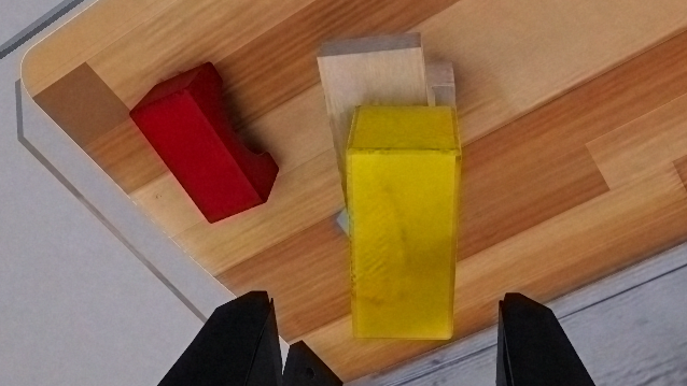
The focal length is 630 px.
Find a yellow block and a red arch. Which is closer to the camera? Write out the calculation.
Yellow block: pixel (395, 184), depth ≈ 15.6 cm
Red arch: pixel (199, 126), depth ≈ 25.5 cm
Compare the depths: 15.6 < 25.5
Closer to the camera: yellow block
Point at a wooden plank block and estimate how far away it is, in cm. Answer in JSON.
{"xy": [358, 67], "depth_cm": 17.3}
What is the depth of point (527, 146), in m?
0.30
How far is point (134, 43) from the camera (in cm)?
27.0
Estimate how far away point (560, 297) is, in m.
0.34
